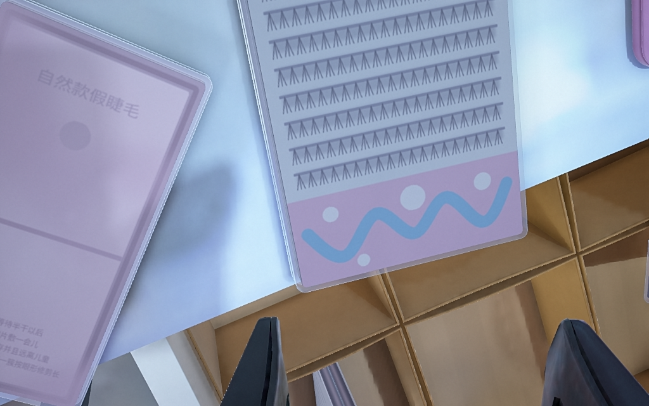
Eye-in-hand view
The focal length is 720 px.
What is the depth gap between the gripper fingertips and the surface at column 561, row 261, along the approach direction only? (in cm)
Something like 20.6 cm.

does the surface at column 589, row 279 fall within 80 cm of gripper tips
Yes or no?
yes

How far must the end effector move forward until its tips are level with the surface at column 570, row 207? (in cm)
22.0 cm more.

